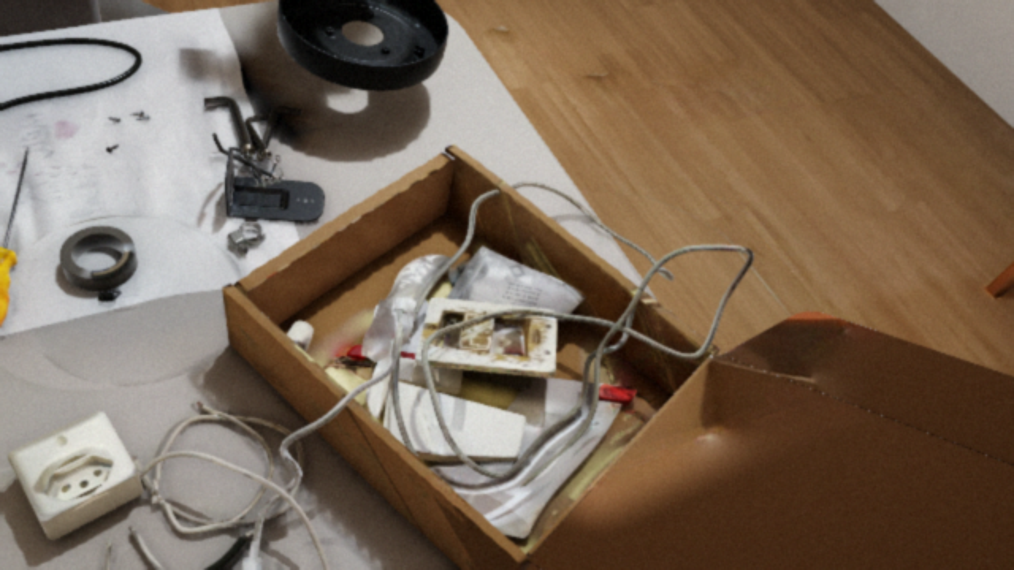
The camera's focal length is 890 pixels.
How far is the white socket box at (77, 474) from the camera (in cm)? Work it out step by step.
Real size ≈ 6.1 cm
Opposite edges: (55, 429), (98, 515)
Size in pixels = √((98 − 55)² + (515 − 429)²) = 96 px
Distance from the camera = focal length × real size / size in pixels = 890 × 6.1 / 96 = 56.6 cm
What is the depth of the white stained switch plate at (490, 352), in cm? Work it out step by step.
Real size ≈ 4.9 cm
Opposite edges: (491, 382), (493, 318)
Size in pixels = √((493 − 491)² + (382 − 318)²) = 64 px
Distance from the camera = focal length × real size / size in pixels = 890 × 4.9 / 64 = 68.1 cm
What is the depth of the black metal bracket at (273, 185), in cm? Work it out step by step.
Real size ≈ 8.3 cm
Opposite edges: (225, 182), (321, 189)
Size in pixels = √((321 − 225)² + (189 − 182)²) = 96 px
Distance from the camera = focal length × real size / size in pixels = 890 × 8.3 / 96 = 76.9 cm
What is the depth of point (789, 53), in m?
2.365
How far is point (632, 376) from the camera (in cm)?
70.6
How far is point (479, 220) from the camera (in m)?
0.757
